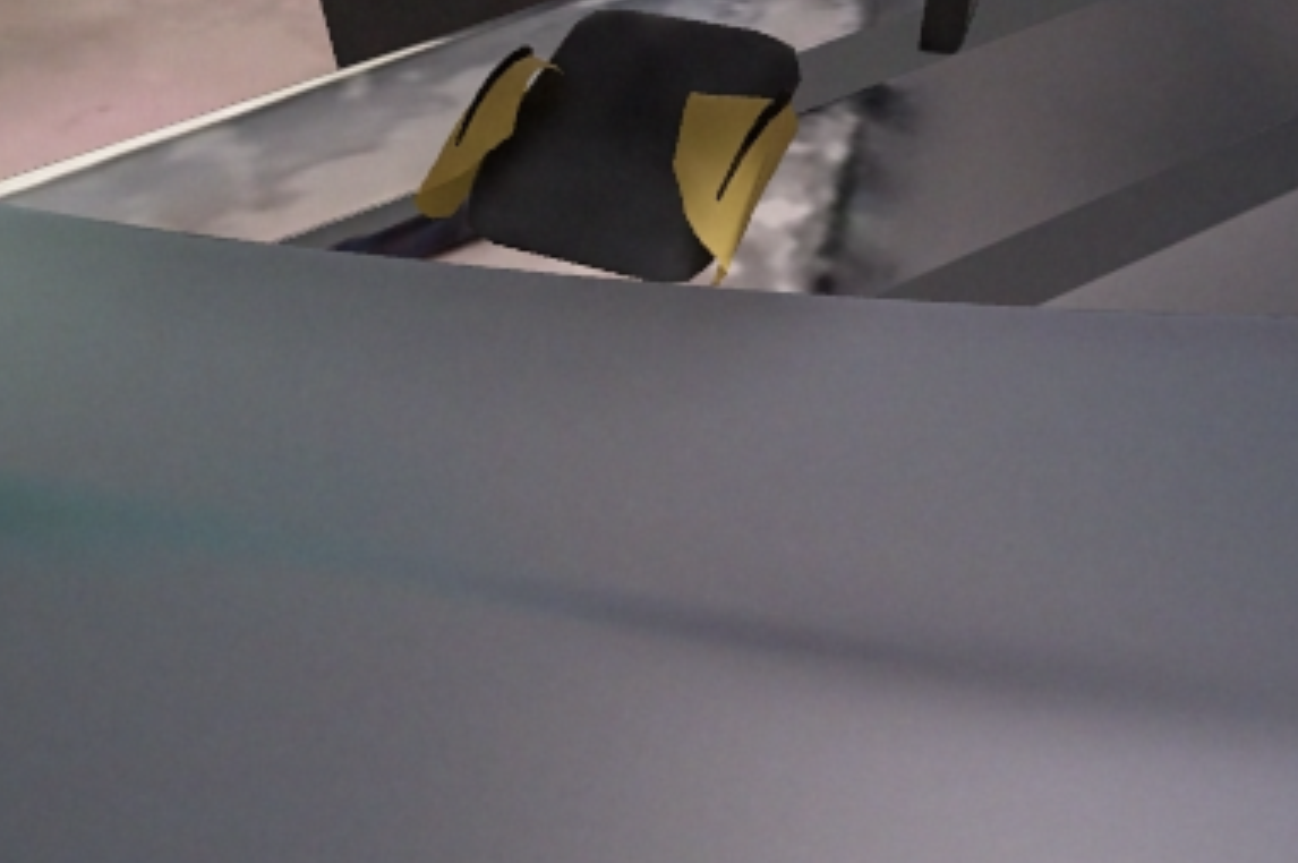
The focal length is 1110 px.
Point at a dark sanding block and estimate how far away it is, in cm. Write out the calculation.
Pixel: (664, 188)
Edges: (472, 99), (774, 174)
Size in the image = sqrt((774 - 472)^2 + (174 - 99)^2) = 311 px
True size: about 6.1 cm
Depth = focal length * true size / size in the image = 1110 * 6.1 / 311 = 21.8 cm
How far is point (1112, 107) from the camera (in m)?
0.233
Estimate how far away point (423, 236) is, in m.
0.242
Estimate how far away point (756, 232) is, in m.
0.216
